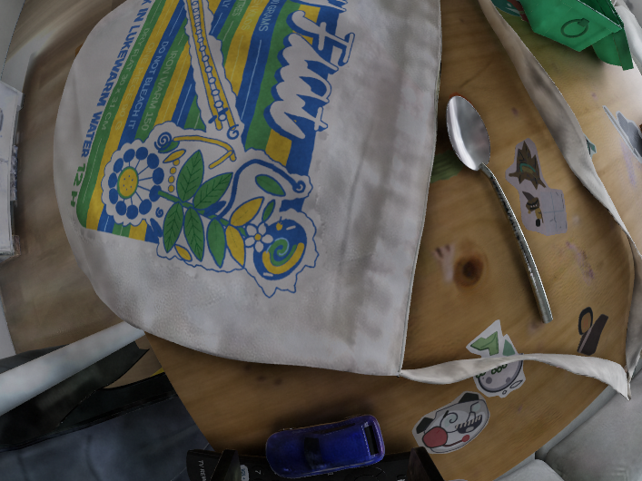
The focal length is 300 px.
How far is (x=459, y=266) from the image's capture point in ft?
0.538

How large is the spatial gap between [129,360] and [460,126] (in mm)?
541

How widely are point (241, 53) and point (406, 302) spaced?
182 millimetres

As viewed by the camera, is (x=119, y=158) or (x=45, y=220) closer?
(x=119, y=158)

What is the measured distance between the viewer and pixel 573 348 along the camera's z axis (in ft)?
0.538

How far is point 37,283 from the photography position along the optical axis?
3.544ft

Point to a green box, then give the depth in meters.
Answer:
[545,6], 0.141 meters

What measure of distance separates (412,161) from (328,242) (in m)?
0.065

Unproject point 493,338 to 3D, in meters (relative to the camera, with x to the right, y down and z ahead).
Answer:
(0.112, 0.063, 0.163)

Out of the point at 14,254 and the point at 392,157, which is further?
the point at 14,254

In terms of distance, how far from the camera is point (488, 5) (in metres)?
0.150

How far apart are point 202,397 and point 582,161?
0.320 metres

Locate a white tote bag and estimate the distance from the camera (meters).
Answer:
(182, 177), 0.159 meters

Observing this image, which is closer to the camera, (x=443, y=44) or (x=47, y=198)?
(x=443, y=44)

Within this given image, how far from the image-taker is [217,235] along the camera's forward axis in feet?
0.509

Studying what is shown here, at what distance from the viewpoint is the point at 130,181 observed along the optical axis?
159mm

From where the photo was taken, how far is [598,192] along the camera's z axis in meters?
0.159

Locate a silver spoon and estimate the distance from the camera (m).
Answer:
[476, 142], 0.166 m

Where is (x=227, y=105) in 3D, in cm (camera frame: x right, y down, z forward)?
(-5.6, -8.2, 16.1)

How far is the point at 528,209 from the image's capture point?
6.53 inches
